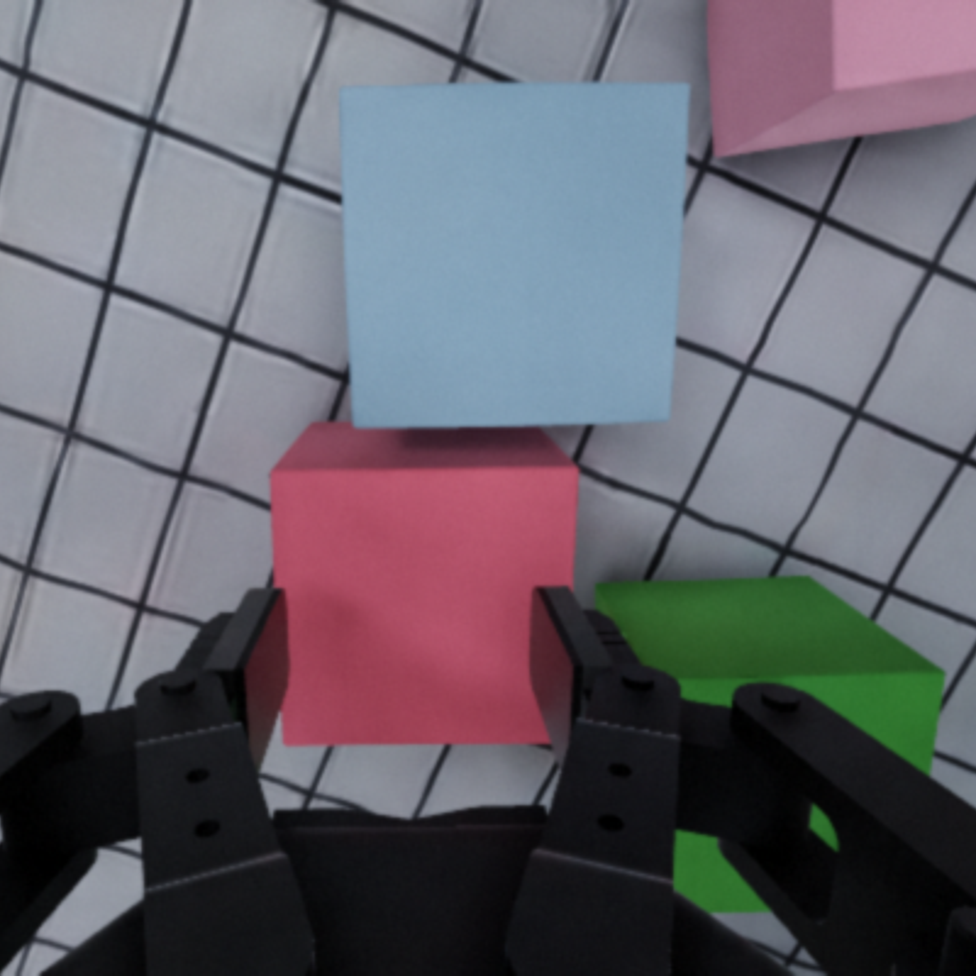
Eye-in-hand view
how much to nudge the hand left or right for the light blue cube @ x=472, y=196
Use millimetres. Right by 14 mm.
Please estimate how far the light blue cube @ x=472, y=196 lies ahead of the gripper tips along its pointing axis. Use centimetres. 2.9 cm.
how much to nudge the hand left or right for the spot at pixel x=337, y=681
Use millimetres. Left by 17 mm.
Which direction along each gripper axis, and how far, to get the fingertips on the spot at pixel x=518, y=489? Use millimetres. Right by 25 mm, up by 24 mm and forward by 27 mm.
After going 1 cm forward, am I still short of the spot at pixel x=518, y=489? Yes.
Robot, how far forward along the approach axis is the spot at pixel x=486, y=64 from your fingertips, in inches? 3.9 in.
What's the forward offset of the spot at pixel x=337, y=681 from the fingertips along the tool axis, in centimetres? 2.7 cm.
